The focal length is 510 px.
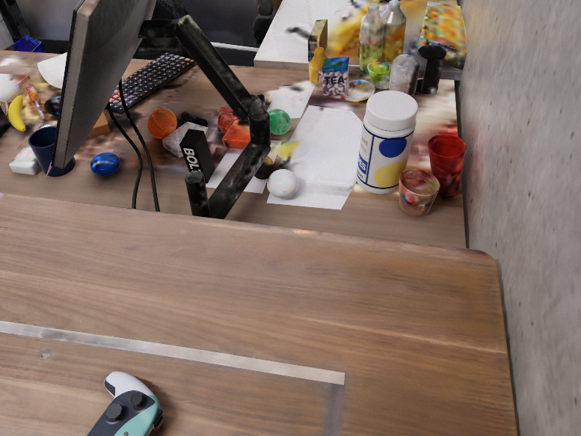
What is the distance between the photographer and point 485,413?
0.670 metres

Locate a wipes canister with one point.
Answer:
(396, 125)

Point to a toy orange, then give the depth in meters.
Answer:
(160, 122), 1.272 meters

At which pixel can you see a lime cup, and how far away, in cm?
(375, 68), 144.7 cm

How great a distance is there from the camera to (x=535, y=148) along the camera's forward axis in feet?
2.425

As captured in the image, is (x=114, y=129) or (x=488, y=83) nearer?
(x=488, y=83)

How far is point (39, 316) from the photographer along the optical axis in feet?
2.537

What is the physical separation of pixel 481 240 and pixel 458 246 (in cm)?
8.1

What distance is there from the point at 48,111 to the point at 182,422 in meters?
1.070

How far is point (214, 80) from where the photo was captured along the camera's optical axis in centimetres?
109.2

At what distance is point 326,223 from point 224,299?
0.390 m

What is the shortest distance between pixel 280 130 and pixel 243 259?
1.727 ft

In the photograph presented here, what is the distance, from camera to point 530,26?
0.835 metres

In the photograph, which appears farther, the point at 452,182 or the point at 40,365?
the point at 452,182

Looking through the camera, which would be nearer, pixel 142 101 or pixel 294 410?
pixel 294 410

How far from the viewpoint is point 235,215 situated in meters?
1.135

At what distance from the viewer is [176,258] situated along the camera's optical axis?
0.843 metres

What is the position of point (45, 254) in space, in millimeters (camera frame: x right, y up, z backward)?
(-420, -63, -854)

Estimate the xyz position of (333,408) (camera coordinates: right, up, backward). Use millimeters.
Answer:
(55, -250, -675)

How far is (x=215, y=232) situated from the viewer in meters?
0.878
